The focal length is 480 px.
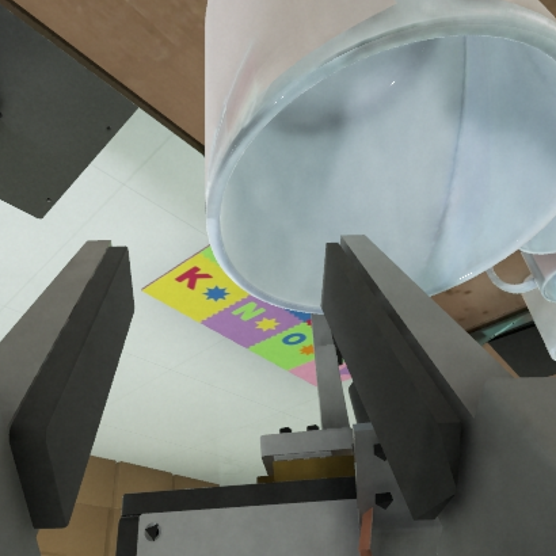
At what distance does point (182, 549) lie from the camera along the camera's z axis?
11.7 centimetres

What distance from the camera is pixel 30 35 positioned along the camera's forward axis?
637 millimetres

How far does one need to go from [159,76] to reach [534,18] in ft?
1.10

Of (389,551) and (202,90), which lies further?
(202,90)

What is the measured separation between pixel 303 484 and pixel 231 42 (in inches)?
4.44

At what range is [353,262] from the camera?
76 millimetres

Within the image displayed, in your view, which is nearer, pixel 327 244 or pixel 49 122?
pixel 327 244

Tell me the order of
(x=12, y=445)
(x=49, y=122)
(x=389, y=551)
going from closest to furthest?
(x=12, y=445)
(x=389, y=551)
(x=49, y=122)

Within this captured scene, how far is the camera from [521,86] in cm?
13.0

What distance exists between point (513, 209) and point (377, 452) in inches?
2.91

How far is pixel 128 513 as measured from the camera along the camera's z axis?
4.85 inches

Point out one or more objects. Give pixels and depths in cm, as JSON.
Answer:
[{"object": "mug", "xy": [441, 111], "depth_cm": 16.7}]

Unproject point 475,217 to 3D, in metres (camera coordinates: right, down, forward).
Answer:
(0.054, -0.016, 0.143)

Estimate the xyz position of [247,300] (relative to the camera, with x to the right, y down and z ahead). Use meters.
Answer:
(-0.123, 0.089, 1.802)

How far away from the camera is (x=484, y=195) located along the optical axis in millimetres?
142

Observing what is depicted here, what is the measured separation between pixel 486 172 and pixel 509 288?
411mm

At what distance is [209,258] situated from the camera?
159.1 centimetres

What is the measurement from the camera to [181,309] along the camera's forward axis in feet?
5.93
